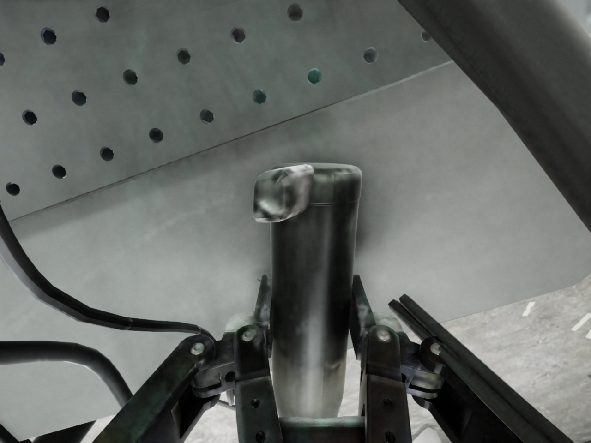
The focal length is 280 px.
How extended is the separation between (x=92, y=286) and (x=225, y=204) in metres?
0.095

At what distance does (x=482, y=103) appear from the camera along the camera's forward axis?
0.141 metres

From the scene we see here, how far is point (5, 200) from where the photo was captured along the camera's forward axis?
13.7 centimetres

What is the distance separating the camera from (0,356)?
0.303 feet

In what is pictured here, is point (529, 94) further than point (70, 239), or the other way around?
point (70, 239)

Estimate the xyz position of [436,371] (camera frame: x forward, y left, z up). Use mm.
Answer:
(101, -50, -54)

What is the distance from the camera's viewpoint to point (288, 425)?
0.276 feet

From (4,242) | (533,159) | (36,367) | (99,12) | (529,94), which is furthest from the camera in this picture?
(36,367)

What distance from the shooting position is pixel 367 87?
0.124 meters

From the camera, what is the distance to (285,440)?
0.080 metres

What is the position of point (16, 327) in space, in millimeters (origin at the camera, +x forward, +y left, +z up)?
(173, 171, -65)

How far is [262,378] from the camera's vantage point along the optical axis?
0.090 metres

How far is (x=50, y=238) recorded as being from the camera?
159mm

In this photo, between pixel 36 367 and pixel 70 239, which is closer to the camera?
pixel 70 239

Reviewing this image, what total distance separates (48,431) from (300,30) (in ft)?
0.960

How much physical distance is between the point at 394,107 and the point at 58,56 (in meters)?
0.153

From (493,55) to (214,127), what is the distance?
0.125 m
